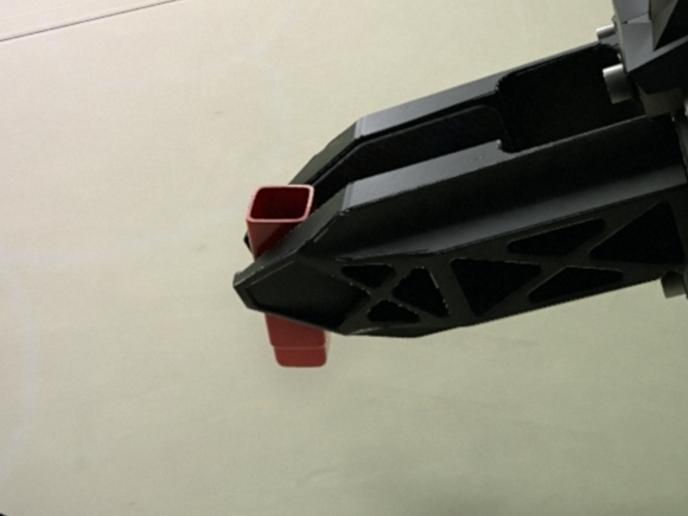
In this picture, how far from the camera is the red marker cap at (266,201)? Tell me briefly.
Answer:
18.0cm, roughly.
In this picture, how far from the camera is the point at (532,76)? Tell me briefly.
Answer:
16.7cm, roughly.
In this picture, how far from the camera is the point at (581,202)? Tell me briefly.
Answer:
14.4cm, roughly.
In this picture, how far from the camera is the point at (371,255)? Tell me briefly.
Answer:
15.6cm, roughly.
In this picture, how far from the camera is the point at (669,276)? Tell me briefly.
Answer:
15.0cm, roughly.
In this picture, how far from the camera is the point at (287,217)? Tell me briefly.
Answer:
18.2cm, roughly.
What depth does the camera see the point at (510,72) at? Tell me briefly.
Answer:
Depth: 16.8cm.
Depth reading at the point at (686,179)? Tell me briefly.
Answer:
Estimated at 13.8cm.
